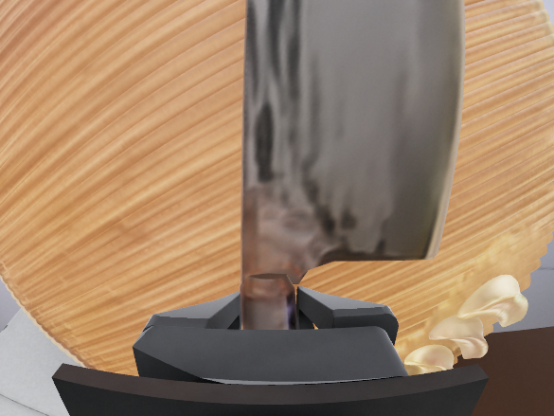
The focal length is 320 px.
closer one (pixel column 158, row 345, the dumpling near column 504, row 290) ... Pixel column 158, row 345
closer one (pixel column 136, row 342, pixel column 107, row 180) ... Pixel column 136, row 342
depth at pixel column 370, row 198 ... 13.9 cm
lens-to-pixel column 30, row 18 distance ... 12.4 cm
